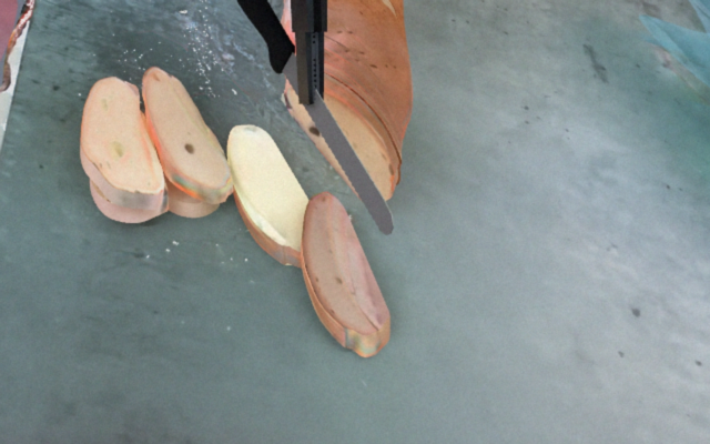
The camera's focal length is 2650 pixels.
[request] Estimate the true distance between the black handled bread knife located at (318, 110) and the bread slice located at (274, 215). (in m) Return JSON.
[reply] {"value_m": 0.09}
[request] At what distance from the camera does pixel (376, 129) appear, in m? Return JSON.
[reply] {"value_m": 2.10}
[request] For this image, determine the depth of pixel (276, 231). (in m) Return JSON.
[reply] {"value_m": 2.06}
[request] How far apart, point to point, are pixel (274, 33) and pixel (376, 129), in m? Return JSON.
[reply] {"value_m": 0.11}
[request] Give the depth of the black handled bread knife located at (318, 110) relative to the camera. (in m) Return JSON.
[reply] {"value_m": 2.04}
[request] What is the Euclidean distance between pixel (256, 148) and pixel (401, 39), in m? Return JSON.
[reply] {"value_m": 0.17}
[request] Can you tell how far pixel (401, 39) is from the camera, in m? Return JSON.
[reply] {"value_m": 2.20}
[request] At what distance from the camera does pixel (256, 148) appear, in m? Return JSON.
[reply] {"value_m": 2.11}
